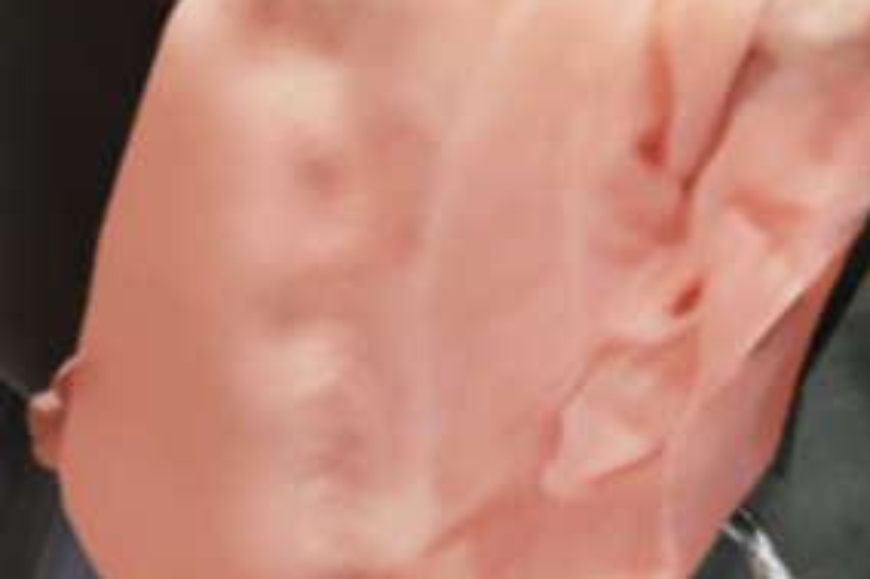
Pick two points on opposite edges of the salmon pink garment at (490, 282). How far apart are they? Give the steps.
Actual size ≈ 27.2 cm
Edge pixels: (131, 135), (787, 404)
Size in the image = √((787 − 131)² + (404 − 135)²) = 709 px
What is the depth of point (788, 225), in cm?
64.4
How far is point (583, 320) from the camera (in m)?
0.64
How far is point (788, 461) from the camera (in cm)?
145.0
